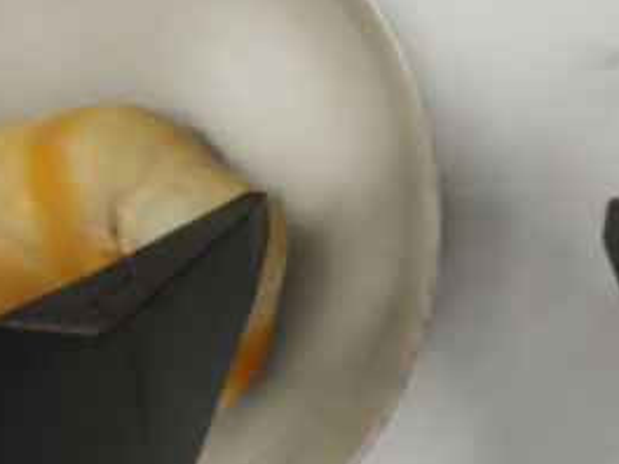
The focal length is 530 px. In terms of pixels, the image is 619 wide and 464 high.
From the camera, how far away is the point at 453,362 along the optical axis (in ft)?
0.58

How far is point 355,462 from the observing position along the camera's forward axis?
0.490 ft

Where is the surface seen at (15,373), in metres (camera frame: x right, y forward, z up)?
(-0.024, 0.051, -0.010)

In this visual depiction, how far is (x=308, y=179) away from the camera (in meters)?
0.17

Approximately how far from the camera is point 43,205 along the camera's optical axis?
0.13 meters

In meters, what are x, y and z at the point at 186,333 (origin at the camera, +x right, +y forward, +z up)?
(-0.016, 0.081, -0.012)

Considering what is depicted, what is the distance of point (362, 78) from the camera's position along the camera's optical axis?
0.15 m

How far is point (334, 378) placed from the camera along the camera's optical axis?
0.17 m

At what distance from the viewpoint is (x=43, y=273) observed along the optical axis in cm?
14.1

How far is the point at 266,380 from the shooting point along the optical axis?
7.14 inches

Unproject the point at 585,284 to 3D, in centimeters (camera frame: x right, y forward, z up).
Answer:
(8.6, 16.4, -1.4)

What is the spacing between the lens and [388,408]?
145 mm
